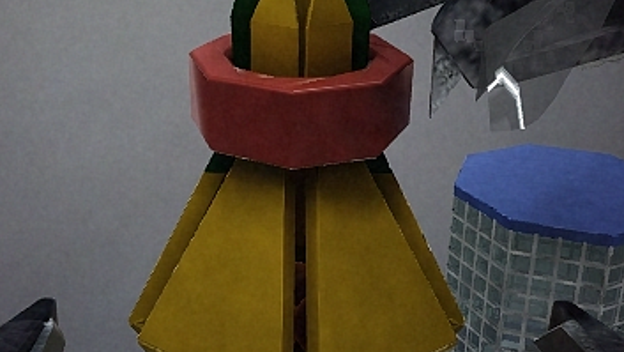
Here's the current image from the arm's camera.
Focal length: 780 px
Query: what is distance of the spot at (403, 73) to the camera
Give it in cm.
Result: roughly 9.7 cm
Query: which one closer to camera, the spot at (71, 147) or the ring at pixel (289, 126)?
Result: the ring at pixel (289, 126)
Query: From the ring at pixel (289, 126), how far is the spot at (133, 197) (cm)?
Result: roughly 56.1 cm
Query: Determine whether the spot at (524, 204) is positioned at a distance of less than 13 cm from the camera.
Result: no
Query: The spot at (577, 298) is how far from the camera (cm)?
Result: roughly 23.7 cm
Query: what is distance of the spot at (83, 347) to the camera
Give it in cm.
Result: roughly 63.4 cm
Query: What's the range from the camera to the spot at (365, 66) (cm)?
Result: roughly 10.0 cm
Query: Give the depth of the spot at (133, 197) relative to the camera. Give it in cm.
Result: roughly 63.1 cm
